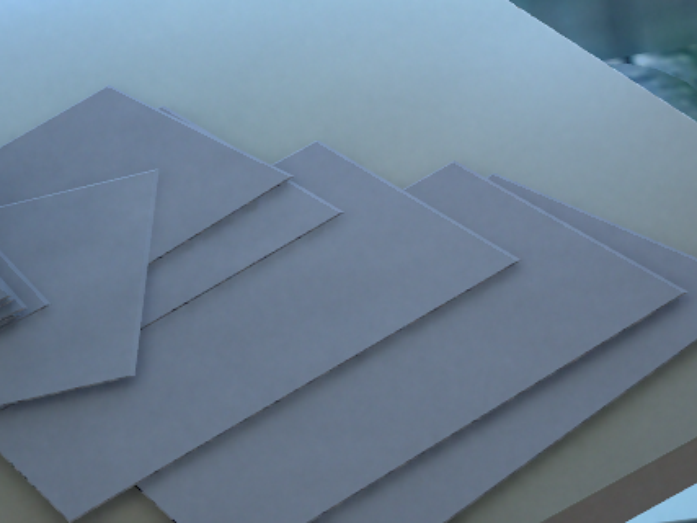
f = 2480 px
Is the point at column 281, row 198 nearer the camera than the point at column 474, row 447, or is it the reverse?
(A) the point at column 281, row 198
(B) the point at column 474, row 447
B

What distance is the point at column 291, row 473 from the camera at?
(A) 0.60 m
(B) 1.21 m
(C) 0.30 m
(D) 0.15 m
B

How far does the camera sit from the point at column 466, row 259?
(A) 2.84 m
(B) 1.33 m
B

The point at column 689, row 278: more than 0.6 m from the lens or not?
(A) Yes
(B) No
A

